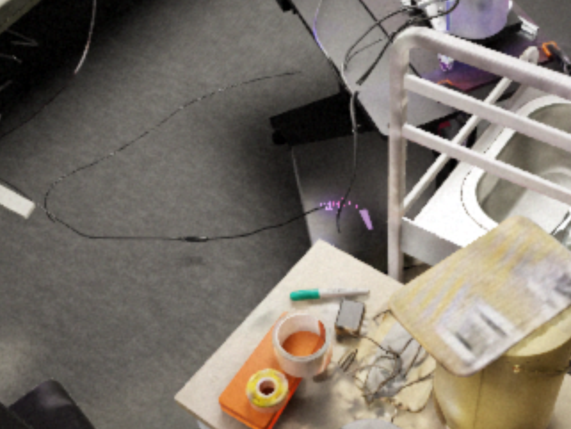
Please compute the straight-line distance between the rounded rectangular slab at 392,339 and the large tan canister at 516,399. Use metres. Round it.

0.3 metres.

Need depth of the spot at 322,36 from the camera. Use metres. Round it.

2.1 metres.

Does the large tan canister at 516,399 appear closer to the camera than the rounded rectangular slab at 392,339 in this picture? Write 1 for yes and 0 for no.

1

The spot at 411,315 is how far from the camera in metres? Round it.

1.1 metres.

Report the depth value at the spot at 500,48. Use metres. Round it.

1.9 metres.

